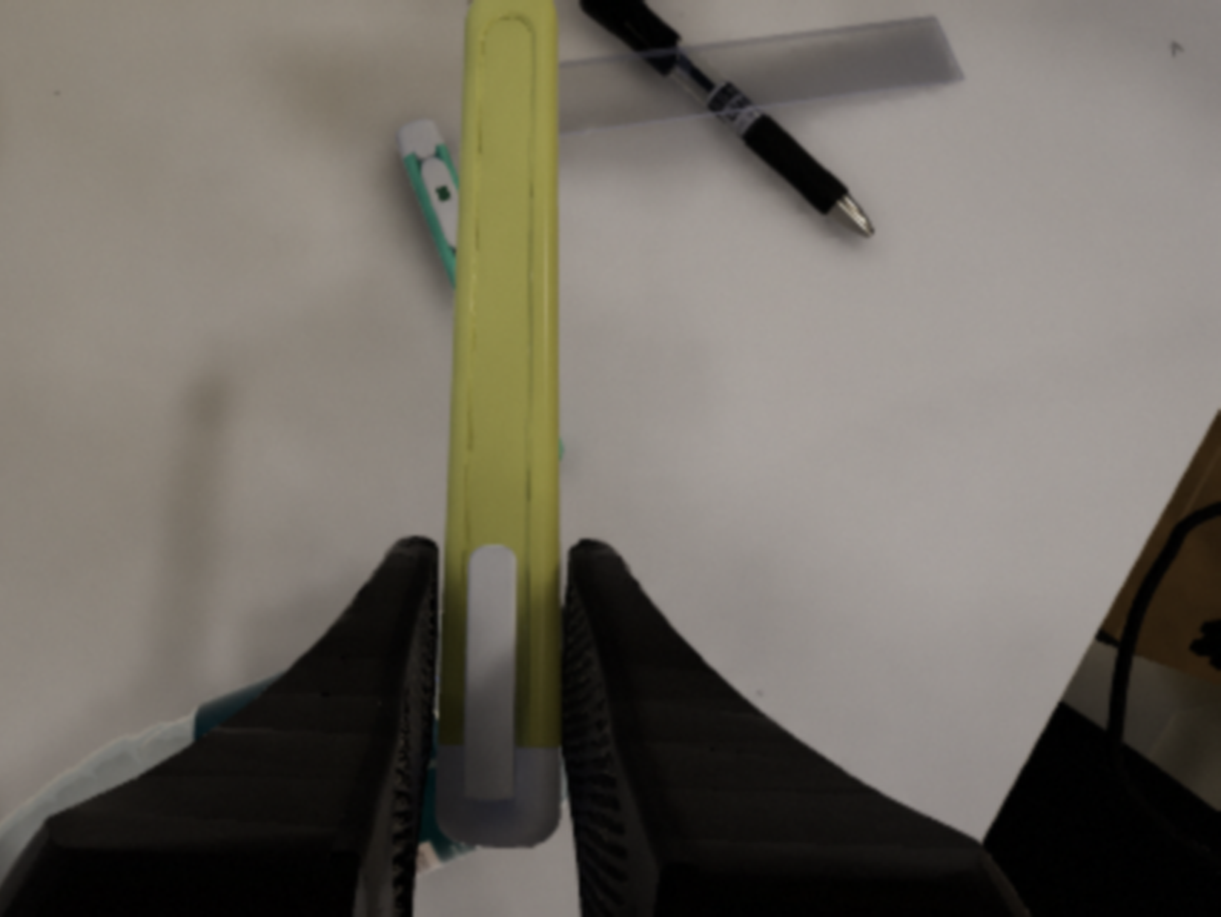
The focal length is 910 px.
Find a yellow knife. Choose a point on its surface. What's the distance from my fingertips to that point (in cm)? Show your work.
Where the fingertips would meet: pixel (499, 597), depth ≈ 12.4 cm
Yellow knife: pixel (514, 247), depth ≈ 12.7 cm
Ahead = object depth - fingertip depth = 12.7 - 12.4 = 0.3 cm
Right of the fingertips ≈ 0.2 cm
Down from the fingertips ≈ -4.8 cm
Total distance = √(ahead² + right² + down²) = √(0.3² + 0.2² + (-4.8)²) = 4.8 cm
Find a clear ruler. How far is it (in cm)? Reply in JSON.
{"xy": [875, 55], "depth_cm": 32.0}
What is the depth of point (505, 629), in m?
0.109
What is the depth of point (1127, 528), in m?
0.284
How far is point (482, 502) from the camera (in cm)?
11.7
